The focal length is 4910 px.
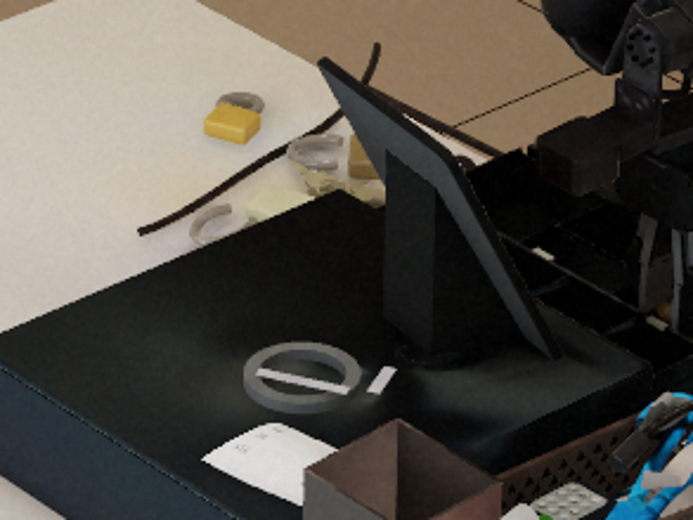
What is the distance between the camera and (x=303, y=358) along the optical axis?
338.0cm

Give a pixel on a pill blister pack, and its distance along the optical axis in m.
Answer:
(559, 504), 3.309 m

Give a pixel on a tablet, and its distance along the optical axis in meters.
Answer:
(438,237), 3.341 meters

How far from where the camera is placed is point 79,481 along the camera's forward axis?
3.348m

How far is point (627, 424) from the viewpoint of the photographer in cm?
336.4

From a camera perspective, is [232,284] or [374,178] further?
[374,178]

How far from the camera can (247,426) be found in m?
3.306

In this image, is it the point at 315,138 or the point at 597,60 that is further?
the point at 315,138

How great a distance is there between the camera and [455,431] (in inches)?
130.08

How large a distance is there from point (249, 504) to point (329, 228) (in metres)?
0.368

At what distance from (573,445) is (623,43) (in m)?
0.283

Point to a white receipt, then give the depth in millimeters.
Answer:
[266, 459], 3248 millimeters

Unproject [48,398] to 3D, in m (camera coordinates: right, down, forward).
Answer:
(-0.203, 0.094, 3.343)

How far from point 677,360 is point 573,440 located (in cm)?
14.8

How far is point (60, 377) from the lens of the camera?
11.015ft

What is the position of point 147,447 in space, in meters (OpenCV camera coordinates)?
(-0.133, 0.126, 3.281)

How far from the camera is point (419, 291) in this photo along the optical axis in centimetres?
337.8

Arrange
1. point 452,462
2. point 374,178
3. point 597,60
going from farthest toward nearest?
point 374,178
point 597,60
point 452,462

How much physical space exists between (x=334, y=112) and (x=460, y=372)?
546mm

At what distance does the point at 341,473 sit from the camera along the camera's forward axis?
3.190 meters
